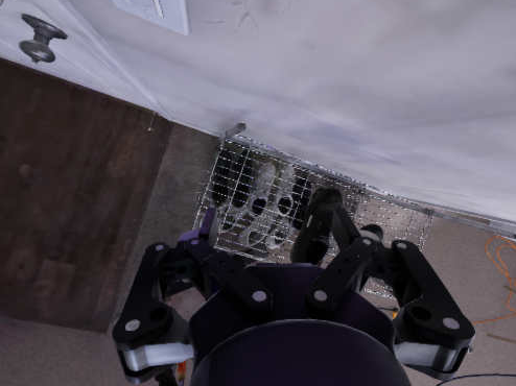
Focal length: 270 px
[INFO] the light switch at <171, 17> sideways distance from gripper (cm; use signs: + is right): -9.7
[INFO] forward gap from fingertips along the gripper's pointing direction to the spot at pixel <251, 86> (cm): 26.0
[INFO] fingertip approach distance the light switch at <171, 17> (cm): 11.4
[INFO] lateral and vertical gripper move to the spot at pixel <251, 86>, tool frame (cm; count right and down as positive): -2.5, -7.2
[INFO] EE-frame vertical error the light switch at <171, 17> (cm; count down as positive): -14.6
